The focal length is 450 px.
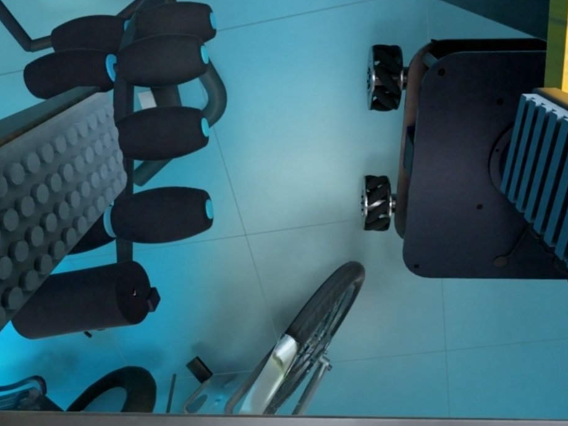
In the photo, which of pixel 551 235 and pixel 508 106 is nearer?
pixel 551 235

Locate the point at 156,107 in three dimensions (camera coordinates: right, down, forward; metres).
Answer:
(-0.193, -0.162, 0.686)

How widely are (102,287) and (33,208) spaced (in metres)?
0.518

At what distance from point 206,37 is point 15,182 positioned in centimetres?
82.8

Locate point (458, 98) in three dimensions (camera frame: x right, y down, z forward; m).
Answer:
(0.316, -0.207, 0.789)

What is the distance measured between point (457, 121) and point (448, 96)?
0.053 metres

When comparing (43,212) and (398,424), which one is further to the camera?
(43,212)

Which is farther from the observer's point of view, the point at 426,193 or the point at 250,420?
the point at 426,193

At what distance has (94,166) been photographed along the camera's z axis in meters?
0.090

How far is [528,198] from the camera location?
89mm

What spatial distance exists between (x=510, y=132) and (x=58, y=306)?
0.777 meters

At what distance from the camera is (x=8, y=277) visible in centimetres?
6.6

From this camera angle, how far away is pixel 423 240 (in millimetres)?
948

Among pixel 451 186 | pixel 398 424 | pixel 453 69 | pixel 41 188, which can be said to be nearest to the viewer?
pixel 398 424

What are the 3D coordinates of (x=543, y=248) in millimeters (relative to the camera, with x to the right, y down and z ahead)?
(473, 65, 795)

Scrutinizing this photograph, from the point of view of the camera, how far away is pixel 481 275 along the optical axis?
38.68 inches

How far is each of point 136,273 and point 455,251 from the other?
671mm

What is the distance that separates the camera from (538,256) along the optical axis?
946 mm

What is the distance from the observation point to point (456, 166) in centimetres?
85.5

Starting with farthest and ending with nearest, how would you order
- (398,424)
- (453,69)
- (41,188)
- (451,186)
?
(451,186) → (453,69) → (41,188) → (398,424)

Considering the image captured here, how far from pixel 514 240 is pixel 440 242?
15.5 cm

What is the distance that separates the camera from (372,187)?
3.519 feet

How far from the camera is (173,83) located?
743mm
